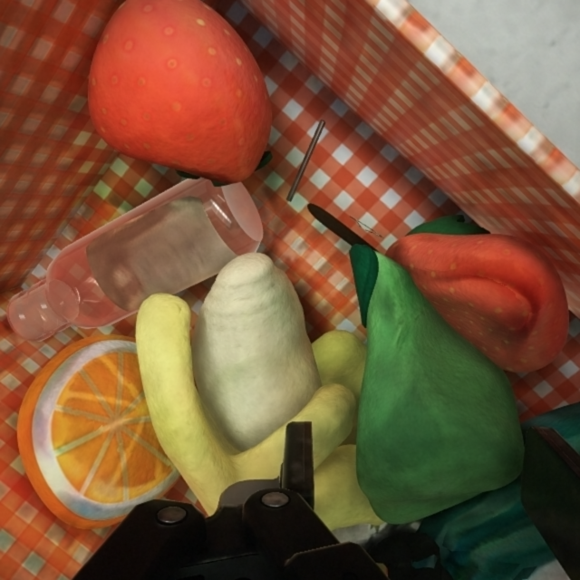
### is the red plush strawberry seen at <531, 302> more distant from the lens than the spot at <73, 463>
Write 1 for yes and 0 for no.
0

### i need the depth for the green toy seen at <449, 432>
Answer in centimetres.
About 15.9 centimetres from the camera.

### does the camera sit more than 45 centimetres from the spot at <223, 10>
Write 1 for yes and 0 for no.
0

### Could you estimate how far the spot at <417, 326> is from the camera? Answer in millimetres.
Its depth is about 168 millimetres.

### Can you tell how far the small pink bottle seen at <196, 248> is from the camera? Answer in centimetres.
Approximately 18.9 centimetres.

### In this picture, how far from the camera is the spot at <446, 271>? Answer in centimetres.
It's about 16.1 centimetres away.

